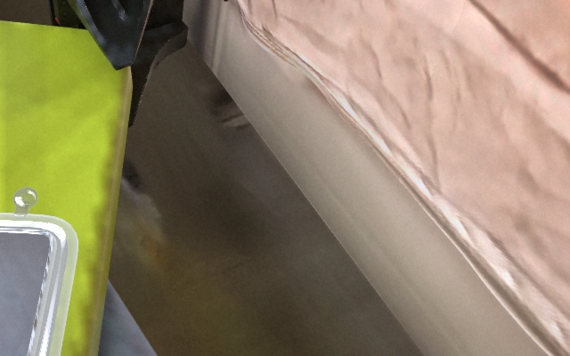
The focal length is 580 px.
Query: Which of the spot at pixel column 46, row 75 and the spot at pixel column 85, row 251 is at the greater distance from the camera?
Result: The spot at pixel column 46, row 75
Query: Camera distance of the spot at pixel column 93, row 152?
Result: 33.5 centimeters
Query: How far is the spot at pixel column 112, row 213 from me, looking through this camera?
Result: 32.8 centimeters
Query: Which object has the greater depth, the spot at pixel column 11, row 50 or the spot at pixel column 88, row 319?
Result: The spot at pixel column 11, row 50
